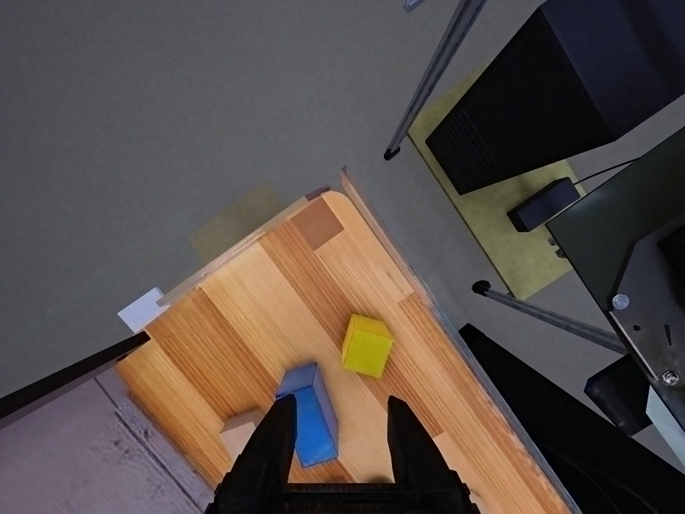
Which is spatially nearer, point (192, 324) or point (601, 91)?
point (192, 324)

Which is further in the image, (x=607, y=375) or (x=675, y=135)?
(x=607, y=375)

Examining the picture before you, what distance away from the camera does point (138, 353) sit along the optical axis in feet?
0.574

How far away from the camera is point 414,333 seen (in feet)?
0.563

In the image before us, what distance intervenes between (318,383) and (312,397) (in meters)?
0.013

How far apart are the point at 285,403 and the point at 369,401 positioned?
9.4cm

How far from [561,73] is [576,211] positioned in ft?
0.682

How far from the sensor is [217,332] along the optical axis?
0.567 feet

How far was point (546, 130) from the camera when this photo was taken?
0.876 feet

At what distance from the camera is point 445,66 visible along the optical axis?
304 mm

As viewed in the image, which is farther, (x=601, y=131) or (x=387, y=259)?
(x=601, y=131)

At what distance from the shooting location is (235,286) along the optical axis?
16.9 centimetres

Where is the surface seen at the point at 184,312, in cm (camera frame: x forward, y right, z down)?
(17.1, -12.9, 4.6)

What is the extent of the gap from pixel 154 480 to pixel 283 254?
7.85 inches

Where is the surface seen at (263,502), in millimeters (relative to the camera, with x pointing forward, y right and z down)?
(75, -28, 89)

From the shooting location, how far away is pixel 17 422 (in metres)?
0.124

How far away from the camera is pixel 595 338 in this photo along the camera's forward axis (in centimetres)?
35.7
